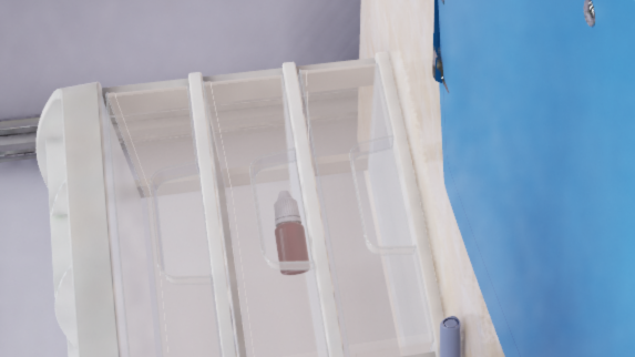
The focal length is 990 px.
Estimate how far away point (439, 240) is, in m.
0.608
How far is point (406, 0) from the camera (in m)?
0.602
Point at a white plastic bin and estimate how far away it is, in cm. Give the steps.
Position in the image: (239, 182)
Opposite edges: (54, 283), (428, 244)
Apparent span = √((428 − 54)² + (283 − 244)²) = 376 px
Actual span ≈ 24.7 cm
Depth = focal length × actual span / apparent span = 990 × 24.7 / 376 = 65.0 cm
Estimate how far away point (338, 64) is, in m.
0.708
